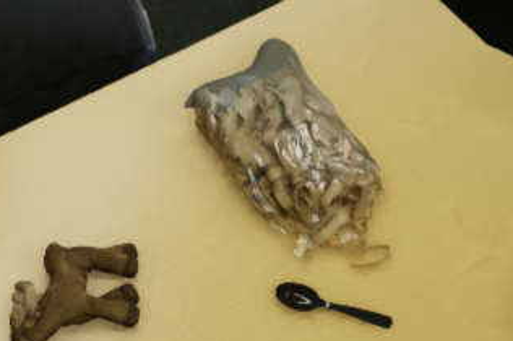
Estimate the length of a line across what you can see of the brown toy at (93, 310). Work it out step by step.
Physical size ≈ 16.7 cm
Edges: (11, 310), (139, 310)
Size in pixels = 139 - 11 = 128 px
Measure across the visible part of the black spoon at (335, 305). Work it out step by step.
Physical size ≈ 15.6 cm
Edges: (275, 291), (392, 320)
Size in pixels = √((392 - 275)² + (320 - 291)²) = 121 px
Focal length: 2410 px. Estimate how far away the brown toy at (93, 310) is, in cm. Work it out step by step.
Distance from the camera = focal length · physical size / size in pixels = 2410 · 16.7 / 128 = 314.4 cm
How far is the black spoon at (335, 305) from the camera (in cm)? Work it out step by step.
Distance from the camera = focal length · physical size / size in pixels = 2410 · 15.6 / 121 = 310.7 cm
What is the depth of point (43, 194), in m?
3.213
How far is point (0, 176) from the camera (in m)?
3.225
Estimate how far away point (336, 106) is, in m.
3.239
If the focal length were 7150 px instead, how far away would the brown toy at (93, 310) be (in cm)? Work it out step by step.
Distance from the camera = focal length · physical size / size in pixels = 7150 · 16.7 / 128 = 932.9 cm
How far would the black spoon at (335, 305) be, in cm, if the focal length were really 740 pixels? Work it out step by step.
Distance from the camera = focal length · physical size / size in pixels = 740 · 15.6 / 121 = 95.4 cm
